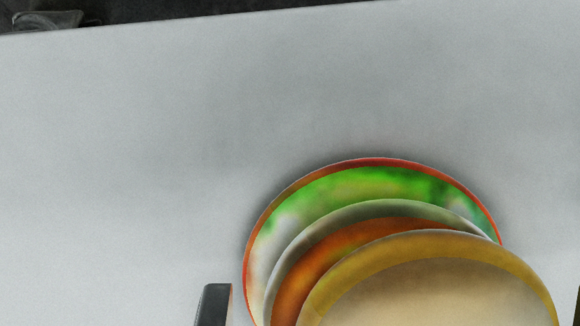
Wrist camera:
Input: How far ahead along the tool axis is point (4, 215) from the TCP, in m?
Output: About 0.014 meters.
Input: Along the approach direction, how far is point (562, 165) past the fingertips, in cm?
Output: Approximately 1.5 centimeters.
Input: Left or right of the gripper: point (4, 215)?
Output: Left.
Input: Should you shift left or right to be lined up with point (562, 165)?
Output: Right, no doubt.
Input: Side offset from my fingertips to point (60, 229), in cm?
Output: Should be 9.4 centimeters to the left.
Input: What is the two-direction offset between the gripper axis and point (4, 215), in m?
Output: The gripper should go 0.110 meters to the left and 0.018 meters up.
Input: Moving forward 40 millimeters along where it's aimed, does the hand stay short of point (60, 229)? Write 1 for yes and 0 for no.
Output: 0
